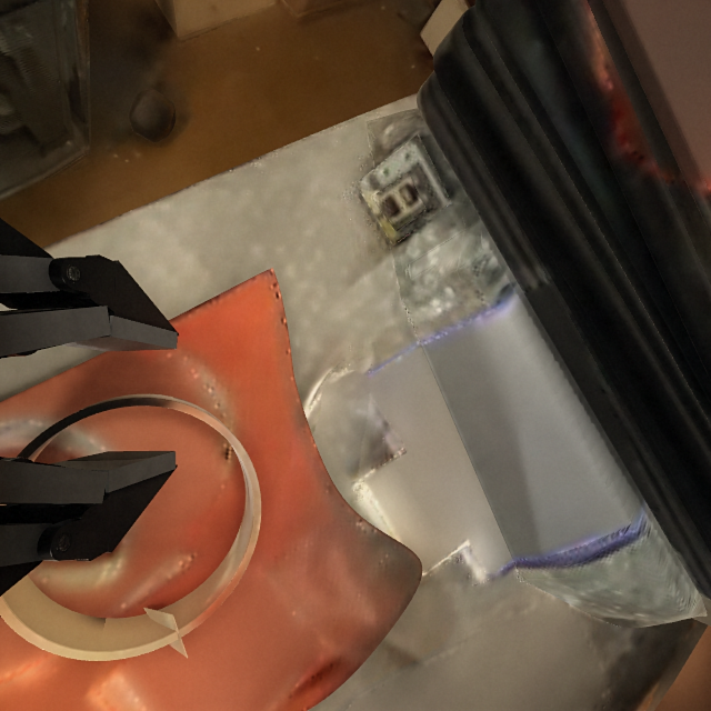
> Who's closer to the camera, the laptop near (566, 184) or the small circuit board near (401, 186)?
The laptop
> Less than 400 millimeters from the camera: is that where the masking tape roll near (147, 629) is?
Yes
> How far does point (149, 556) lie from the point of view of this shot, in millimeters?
195 millimeters
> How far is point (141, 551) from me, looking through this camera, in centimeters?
19.4 centimeters
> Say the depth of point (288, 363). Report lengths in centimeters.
22.6 centimeters
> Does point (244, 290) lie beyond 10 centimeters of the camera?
Yes
